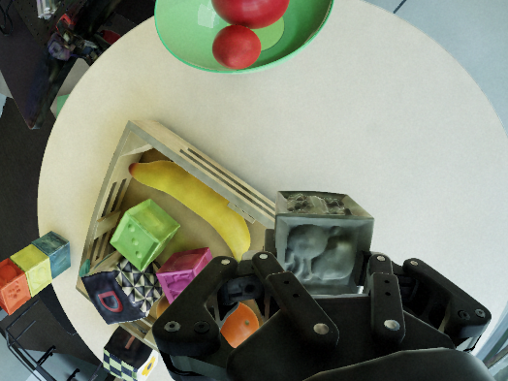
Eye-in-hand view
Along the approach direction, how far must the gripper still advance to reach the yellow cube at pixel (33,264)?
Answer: The yellow cube at pixel (33,264) is 69 mm ahead.
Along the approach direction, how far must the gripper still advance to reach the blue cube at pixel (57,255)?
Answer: The blue cube at pixel (57,255) is 123 mm ahead.
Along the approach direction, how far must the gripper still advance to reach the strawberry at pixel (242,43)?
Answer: The strawberry at pixel (242,43) is 65 mm ahead.
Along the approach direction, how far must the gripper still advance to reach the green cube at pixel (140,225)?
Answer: The green cube at pixel (140,225) is 73 mm ahead.
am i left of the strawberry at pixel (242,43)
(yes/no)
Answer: no
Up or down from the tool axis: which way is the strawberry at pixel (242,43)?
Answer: In the end effector's frame, the vertical direction toward the strawberry at pixel (242,43) is up.
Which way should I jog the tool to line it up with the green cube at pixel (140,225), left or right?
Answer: It's left for the green cube at pixel (140,225).
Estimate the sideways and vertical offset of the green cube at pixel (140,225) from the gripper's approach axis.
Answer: In the tool frame, pointing the fingers straight at the green cube at pixel (140,225) calls for a shift of 170 mm to the left and 17 mm down.
